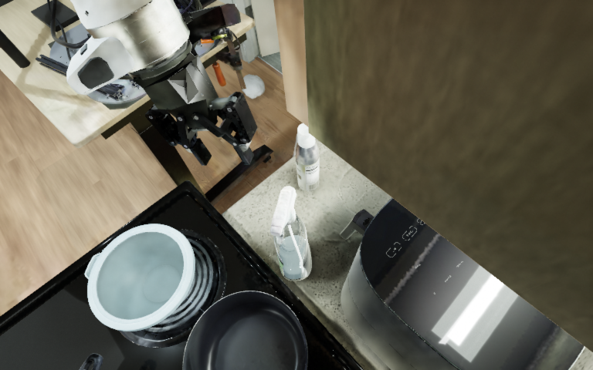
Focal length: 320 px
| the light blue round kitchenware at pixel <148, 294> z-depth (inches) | 21.6 |
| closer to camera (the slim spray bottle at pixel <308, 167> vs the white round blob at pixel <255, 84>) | slim spray bottle |
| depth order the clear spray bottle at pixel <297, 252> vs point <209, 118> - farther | clear spray bottle at pixel <297, 252> |
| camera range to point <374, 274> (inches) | 16.1 |
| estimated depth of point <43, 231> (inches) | 69.5 |
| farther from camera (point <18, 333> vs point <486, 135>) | point <18, 333> |
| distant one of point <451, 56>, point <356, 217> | point <356, 217> |
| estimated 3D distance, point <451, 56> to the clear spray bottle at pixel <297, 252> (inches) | 20.5 |
